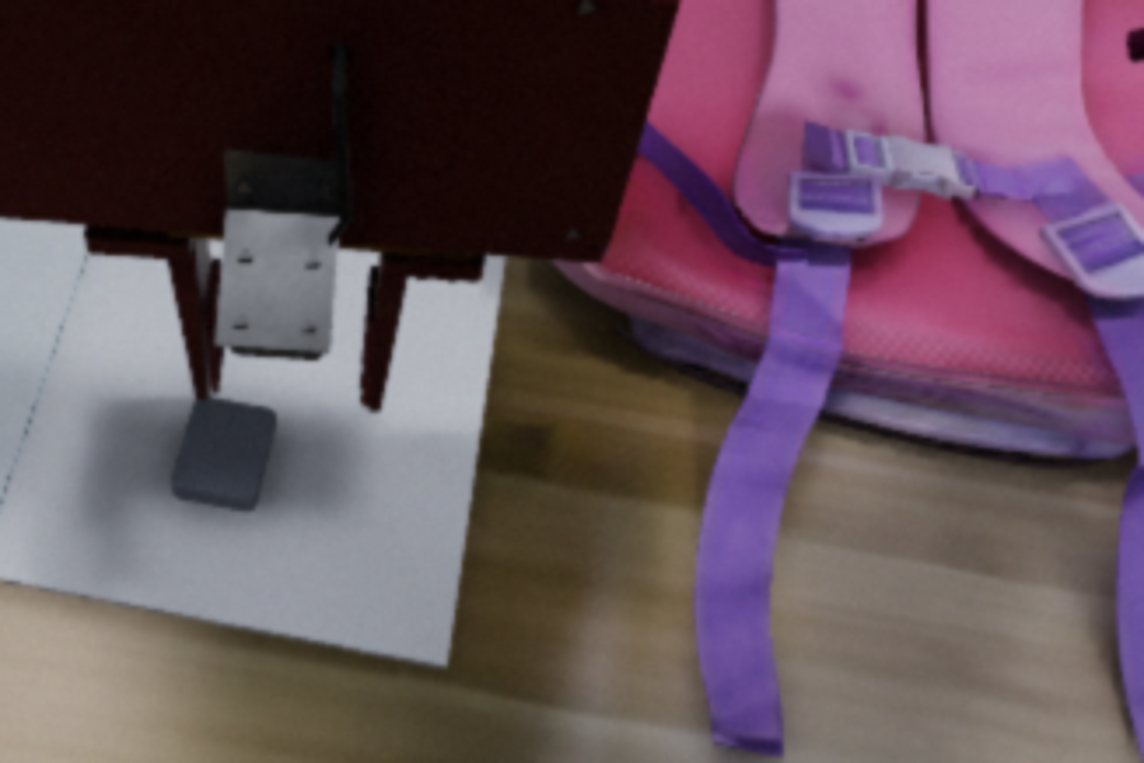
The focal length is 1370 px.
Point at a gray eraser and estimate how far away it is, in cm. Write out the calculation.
Pixel: (225, 474)
Opposite edges: (211, 503), (236, 402)
Apparent span = sqrt((236 - 211)^2 + (503 - 402)^2) = 104 px
Actual span ≈ 3.6 cm
Depth = focal length * actual span / apparent span = 1370 * 3.6 / 104 = 47.4 cm
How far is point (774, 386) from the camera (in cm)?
46.5
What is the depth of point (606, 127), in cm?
30.6
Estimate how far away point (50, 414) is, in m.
0.458
